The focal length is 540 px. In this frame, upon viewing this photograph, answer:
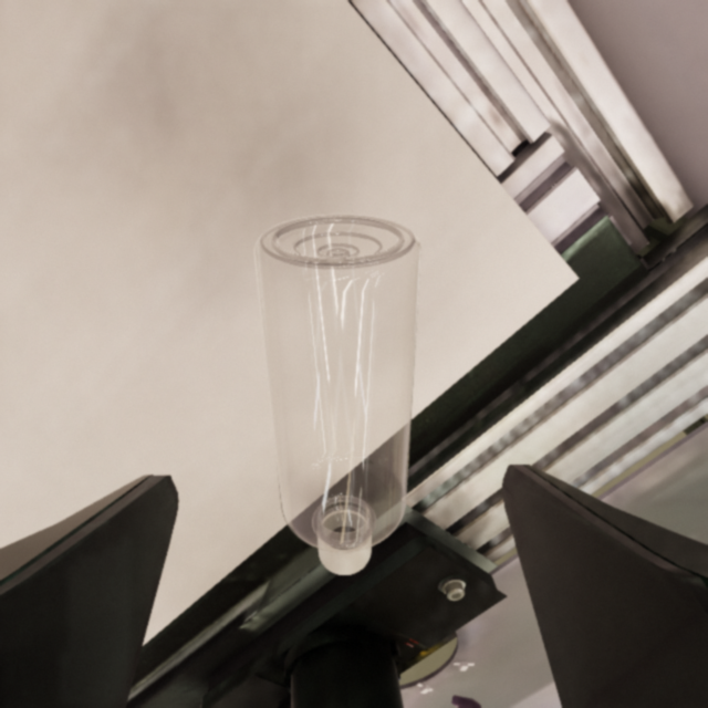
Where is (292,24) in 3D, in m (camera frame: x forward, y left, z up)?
(0.177, 0.020, 0.109)

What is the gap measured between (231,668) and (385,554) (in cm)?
13.7

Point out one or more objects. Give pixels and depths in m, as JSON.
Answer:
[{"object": "clear plastic bottle", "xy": [320, 424], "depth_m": 0.192}]

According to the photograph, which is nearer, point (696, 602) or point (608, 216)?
point (696, 602)

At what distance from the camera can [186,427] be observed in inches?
10.00

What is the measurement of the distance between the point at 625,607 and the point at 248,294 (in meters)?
0.176

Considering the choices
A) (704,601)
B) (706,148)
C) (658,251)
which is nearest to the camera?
(704,601)

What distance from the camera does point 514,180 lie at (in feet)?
0.759

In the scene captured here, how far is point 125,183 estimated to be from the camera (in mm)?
195

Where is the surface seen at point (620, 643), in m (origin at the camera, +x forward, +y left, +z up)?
(0.088, -0.044, -0.047)

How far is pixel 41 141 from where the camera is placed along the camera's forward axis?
185mm

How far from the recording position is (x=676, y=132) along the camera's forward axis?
0.757 feet

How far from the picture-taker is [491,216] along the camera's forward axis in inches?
8.62

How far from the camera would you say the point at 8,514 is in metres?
0.268

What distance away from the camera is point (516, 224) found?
22.2cm

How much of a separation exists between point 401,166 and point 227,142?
6.5cm

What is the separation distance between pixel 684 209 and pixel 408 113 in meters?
0.160

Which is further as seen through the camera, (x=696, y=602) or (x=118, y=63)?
(x=118, y=63)
